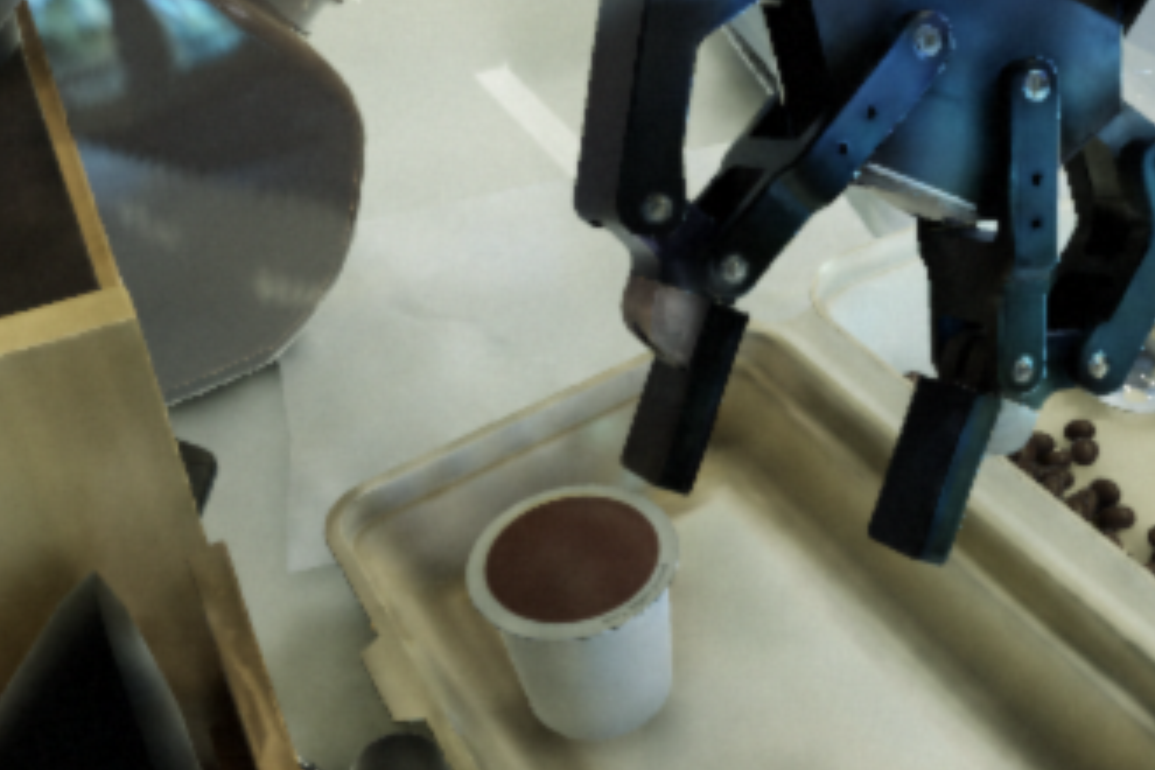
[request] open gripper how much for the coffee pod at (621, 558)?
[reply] 4.5 cm
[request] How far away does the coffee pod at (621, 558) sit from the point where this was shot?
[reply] 32.5 cm
